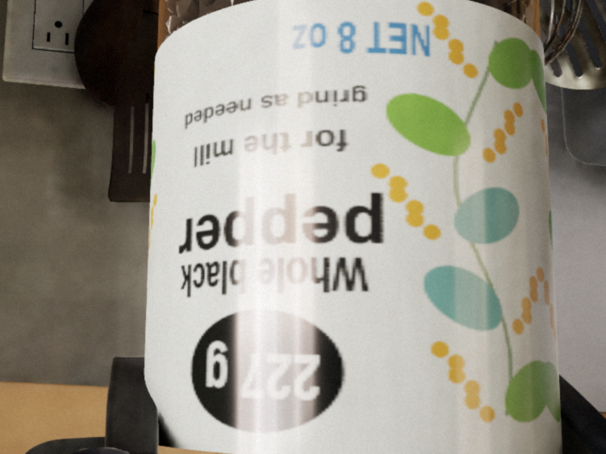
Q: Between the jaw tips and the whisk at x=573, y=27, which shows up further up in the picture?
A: the whisk at x=573, y=27
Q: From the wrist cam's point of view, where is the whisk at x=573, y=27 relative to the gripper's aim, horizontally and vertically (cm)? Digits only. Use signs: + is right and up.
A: +18.6, +5.5
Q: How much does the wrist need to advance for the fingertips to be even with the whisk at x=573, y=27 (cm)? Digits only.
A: 33.0
